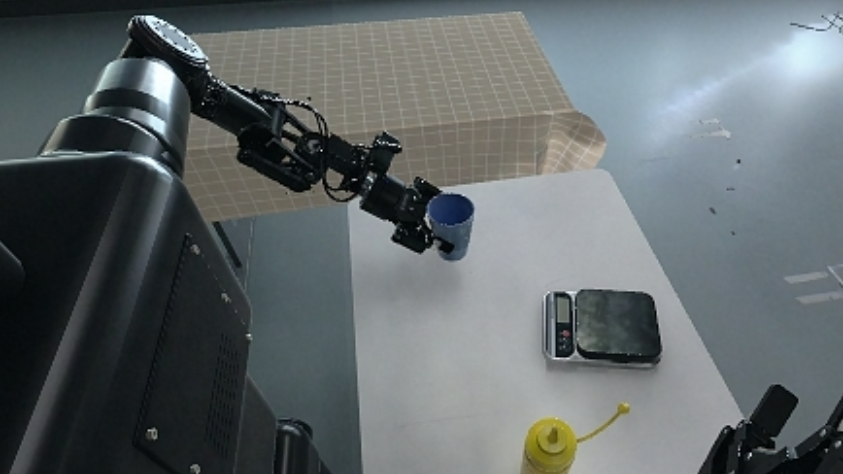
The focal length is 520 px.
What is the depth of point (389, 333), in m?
0.922
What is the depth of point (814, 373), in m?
1.748
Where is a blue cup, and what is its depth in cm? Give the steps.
Position in the image: (441, 210)
Opposite edges: (450, 192), (450, 262)
Apparent size = 262 - 192 = 70 px
Real size ≈ 12.3 cm
Depth = focal length × real size / apparent size = 520 × 12.3 / 70 = 91.4 cm
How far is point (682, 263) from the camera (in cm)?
205.0
